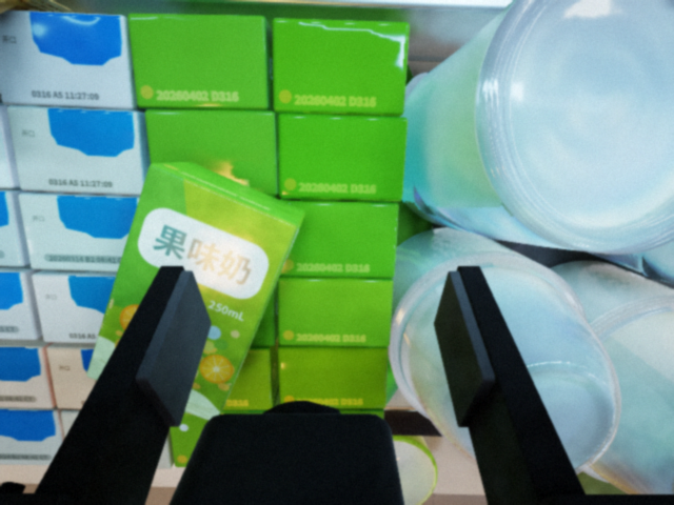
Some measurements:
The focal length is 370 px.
depth order the white milk carton at (58, 165) vs the spot at (37, 449) - farther = The spot at (37, 449).
which nearer the spot at (618, 6) vs the spot at (113, 215) = The spot at (618, 6).
the green drink carton at (353, 163) observed depth = 0.190 meters.
the spot at (312, 404) camera depth = 0.054 meters.
depth reading for the spot at (77, 177) = 0.192 meters.
the spot at (250, 102) camera distance = 0.183 meters.
